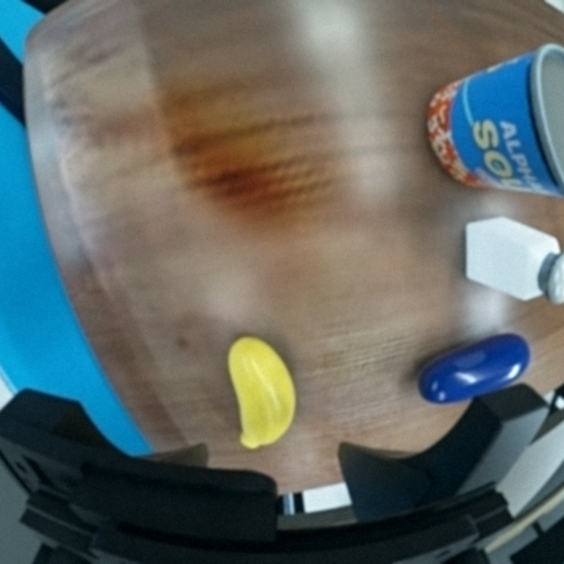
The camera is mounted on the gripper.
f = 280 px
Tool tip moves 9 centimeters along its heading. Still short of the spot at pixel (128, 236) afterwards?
No.
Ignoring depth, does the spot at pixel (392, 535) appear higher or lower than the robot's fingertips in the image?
Lower.
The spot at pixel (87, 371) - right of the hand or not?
No.
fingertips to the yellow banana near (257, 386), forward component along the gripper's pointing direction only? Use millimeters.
About 18 millimeters.
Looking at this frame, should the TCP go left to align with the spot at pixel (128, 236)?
Yes.
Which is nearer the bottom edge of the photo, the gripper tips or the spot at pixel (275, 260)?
The gripper tips.
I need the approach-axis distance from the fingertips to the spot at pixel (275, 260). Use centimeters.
About 4.6 centimeters.
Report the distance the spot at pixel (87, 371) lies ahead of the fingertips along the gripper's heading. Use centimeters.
About 7.5 centimeters.
